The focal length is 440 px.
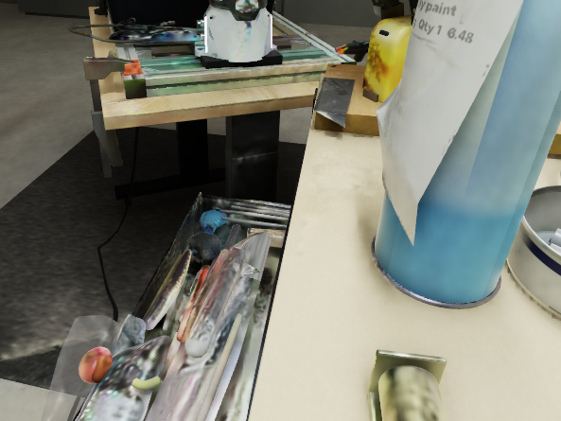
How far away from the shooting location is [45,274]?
144.8cm

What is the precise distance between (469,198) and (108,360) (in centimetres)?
28.9

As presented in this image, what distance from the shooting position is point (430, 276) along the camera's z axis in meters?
0.226

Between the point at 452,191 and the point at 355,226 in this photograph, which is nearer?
the point at 452,191

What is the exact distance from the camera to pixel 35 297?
1.374 metres

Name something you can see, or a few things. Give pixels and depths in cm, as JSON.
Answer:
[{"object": "small metal roll", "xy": [405, 396], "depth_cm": 16.7}, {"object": "tall spray can", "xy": [481, 21], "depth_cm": 15.1}]

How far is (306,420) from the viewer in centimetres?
18.3

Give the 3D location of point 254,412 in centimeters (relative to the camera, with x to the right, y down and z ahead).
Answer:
(-1.2, 7.6, 18.4)

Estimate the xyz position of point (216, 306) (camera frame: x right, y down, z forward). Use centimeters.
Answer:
(-5.7, 7.7, 38.5)

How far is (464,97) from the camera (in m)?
0.160

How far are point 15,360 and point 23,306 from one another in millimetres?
193

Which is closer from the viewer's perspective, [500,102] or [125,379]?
[500,102]

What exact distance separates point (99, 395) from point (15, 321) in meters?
1.189

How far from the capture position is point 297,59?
0.980 meters

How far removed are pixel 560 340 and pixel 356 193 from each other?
13.7 centimetres

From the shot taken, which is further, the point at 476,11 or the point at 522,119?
the point at 522,119

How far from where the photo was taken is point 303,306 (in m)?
0.228

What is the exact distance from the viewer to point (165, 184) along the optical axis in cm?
171.4
